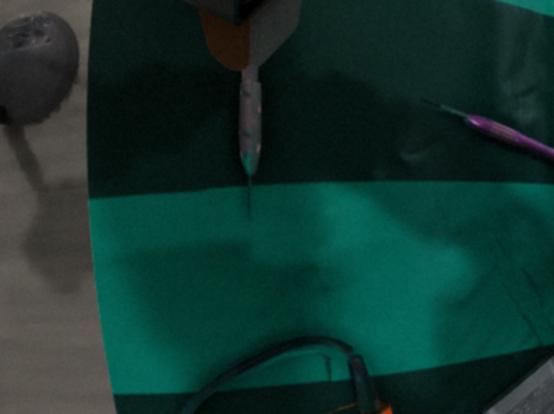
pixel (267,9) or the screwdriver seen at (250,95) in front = Pixel (267,9)
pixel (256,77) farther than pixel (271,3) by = 5.4 cm
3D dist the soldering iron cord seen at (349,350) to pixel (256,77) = 12.3 cm
